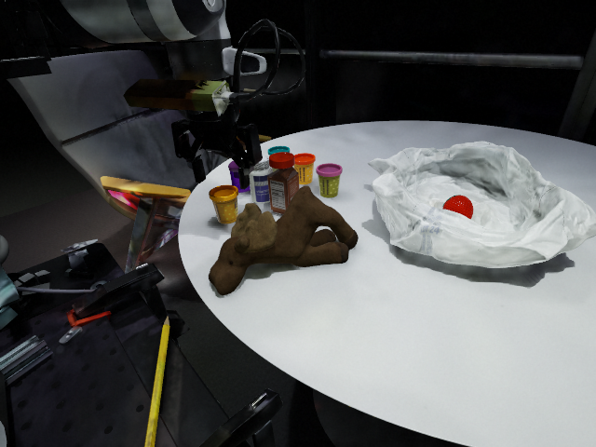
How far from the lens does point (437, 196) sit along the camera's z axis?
630mm

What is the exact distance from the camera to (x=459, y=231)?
1.365 ft

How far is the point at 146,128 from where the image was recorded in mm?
1565

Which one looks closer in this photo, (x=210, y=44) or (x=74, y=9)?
(x=74, y=9)

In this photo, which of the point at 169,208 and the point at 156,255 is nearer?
the point at 169,208

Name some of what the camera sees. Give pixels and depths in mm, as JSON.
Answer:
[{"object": "purple-lidded play dough tub", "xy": [328, 183], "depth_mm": 640}, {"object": "white bag", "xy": [505, 215], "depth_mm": 556}, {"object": "brown plush animal", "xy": [287, 244], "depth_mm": 449}, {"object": "yellow pencil", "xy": [149, 433], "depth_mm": 259}]

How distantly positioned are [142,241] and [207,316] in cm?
40.2

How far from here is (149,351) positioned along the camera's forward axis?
354 mm

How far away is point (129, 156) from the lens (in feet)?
4.73

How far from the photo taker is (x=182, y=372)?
33.2cm

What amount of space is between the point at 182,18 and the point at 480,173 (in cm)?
55.5

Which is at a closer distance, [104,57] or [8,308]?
[8,308]

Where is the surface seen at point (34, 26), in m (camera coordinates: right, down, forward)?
(-0.378, -0.283, 0.479)

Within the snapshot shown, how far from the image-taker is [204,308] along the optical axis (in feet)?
4.67

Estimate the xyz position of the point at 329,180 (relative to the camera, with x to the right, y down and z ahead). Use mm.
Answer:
(59, -82, 635)

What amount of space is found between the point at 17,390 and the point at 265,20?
17.30 inches

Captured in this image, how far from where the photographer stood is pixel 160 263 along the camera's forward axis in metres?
1.71

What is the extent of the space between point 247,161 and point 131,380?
12.93 inches
